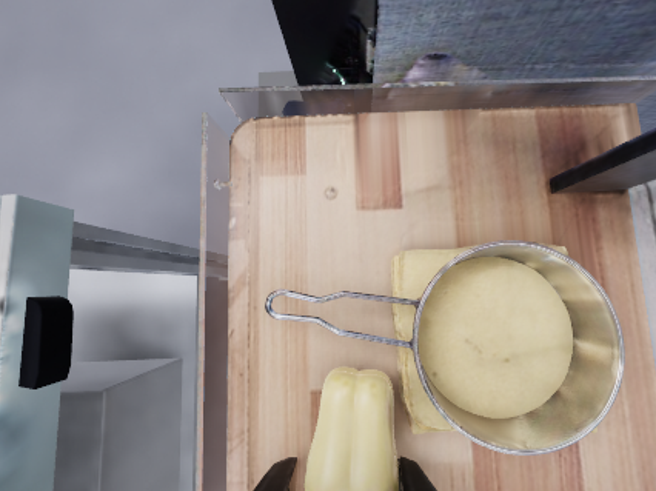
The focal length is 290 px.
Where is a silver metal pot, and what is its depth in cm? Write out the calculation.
Location: (592, 303)
Opposite edges: (420, 382), (508, 240)
Span in the image = √((508 - 420)² + (382 - 240)²) = 167 px
Real span ≈ 8.2 cm
Distance from the camera = focal length × real span / span in the image = 290 × 8.2 / 167 = 14.2 cm
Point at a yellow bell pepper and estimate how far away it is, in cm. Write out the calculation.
Location: (342, 453)
Opposite edges: (311, 445), (395, 445)
Span in the image = 395 - 311 = 84 px
Real span ≈ 4.0 cm
Distance from the camera = focal length × real span / span in the image = 290 × 4.0 / 84 = 13.8 cm
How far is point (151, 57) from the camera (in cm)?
79.1
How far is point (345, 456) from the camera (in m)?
0.130
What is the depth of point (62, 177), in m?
0.753
